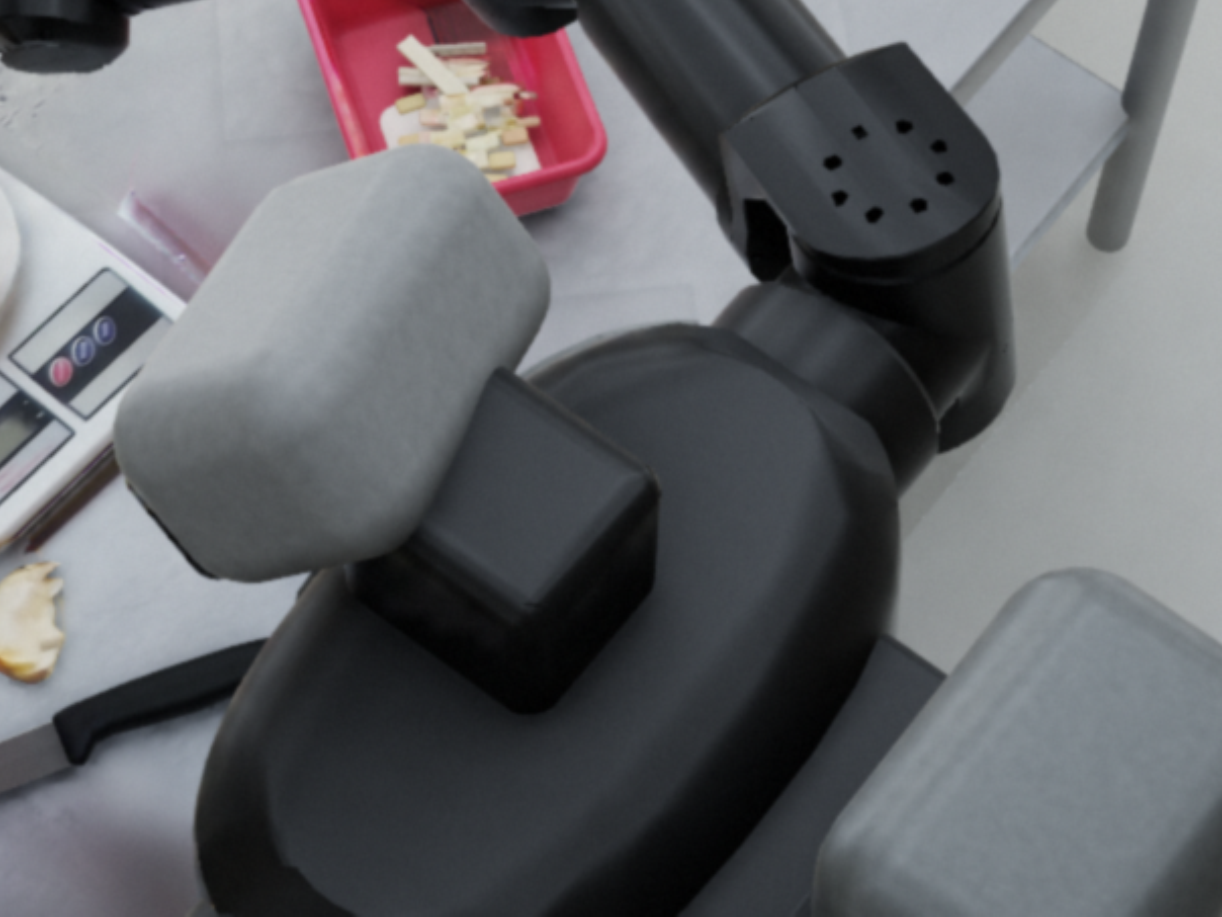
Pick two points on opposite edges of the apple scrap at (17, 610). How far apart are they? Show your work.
Physical span: about 6.1 cm
Opposite edges: (17, 568), (17, 680)
Span in the image = 680 - 568 = 112 px
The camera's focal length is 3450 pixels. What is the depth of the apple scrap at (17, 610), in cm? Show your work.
Distance from the camera = focal length * physical span / span in the image = 3450 * 6.1 / 112 = 187.9 cm
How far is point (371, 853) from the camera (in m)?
1.195
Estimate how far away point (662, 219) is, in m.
1.959
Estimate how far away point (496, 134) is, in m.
1.943
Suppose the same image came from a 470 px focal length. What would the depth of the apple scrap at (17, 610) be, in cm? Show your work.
Distance from the camera = focal length * physical span / span in the image = 470 * 6.1 / 112 = 25.6 cm
